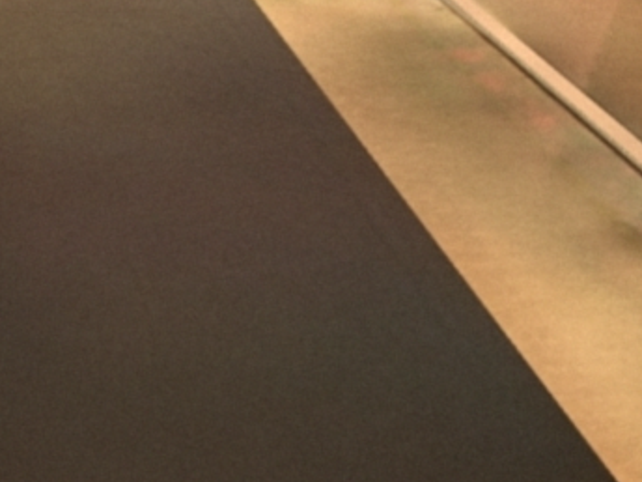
Input: Work out how far the surface at <71, 210> is from the camera's viewpoint. [m] Roughly is fine.
Output: 1.3
Input: Which of these is closer to the viewer: the surface at <148, 447> or the surface at <140, 312>?
Output: surface at <148, 447>
Input: Does the surface at <144, 182> appear deeper in the image than the surface at <594, 324>? Answer yes or no.
Output: no
Input: Could you work out the distance between the surface at <71, 210> and the surface at <15, 357> (m)? Roughly is fine.
Output: 0.3
Input: From the camera's point of view, which is nearer: the surface at <15, 357> or the surface at <243, 105>?
Output: surface at <15, 357>
Input: How far is the surface at <144, 182> from the surface at <594, 324> (m)? Roughly is fine.
Output: 1.7
Input: Quick check: how far is the surface at <140, 312> from the surface at <243, 105> (m)? Roughly is fine.
Output: 0.5
